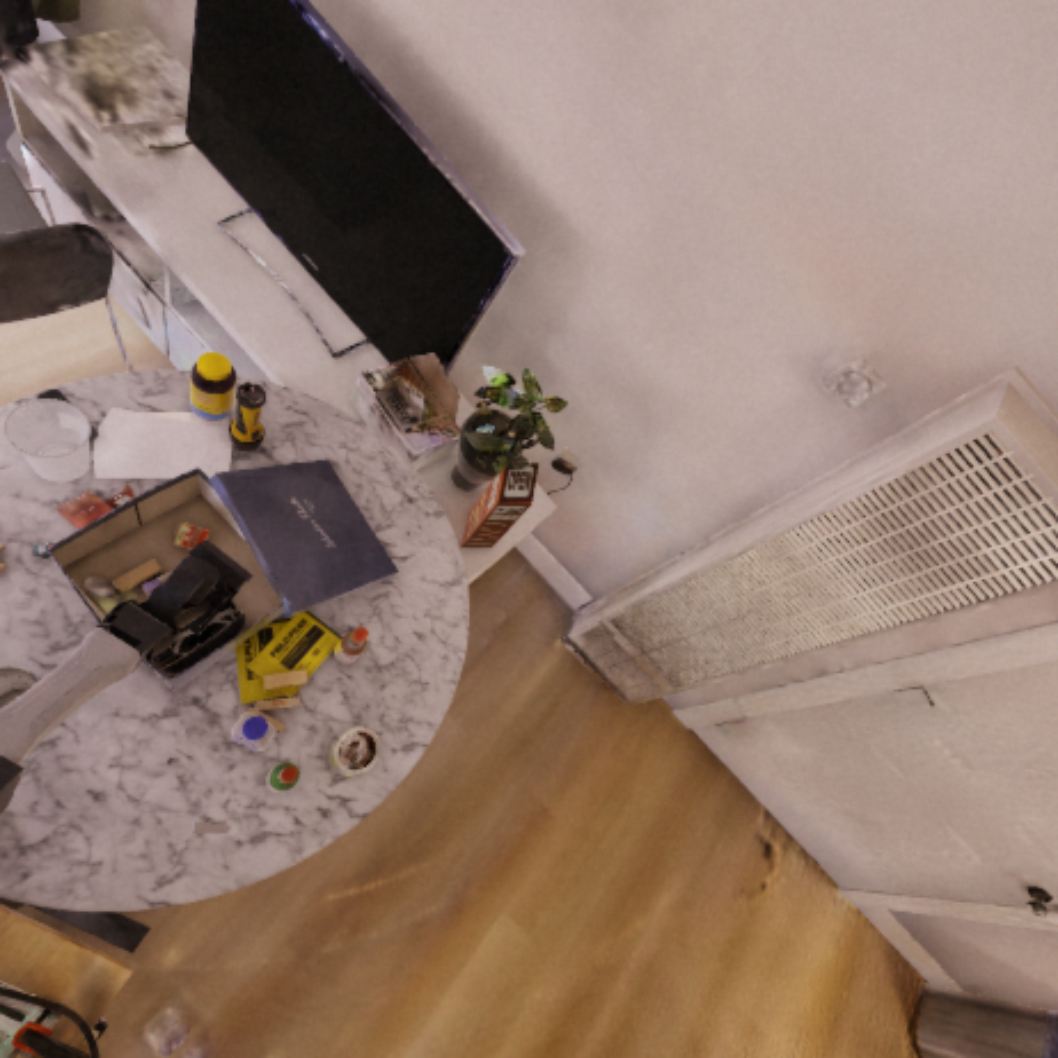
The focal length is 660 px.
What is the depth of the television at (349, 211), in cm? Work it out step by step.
Actual size ≈ 95.2 cm
Endpoints: (194, 33), (465, 345)
Apparent size = sqrt((465 - 194)^2 + (345 - 33)^2) = 413 px
Depth = focal length * actual size / apparent size = 660 * 95.2 / 413 = 152.1 cm
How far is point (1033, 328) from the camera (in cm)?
113.5
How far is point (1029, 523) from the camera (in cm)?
118.6
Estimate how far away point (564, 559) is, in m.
2.403
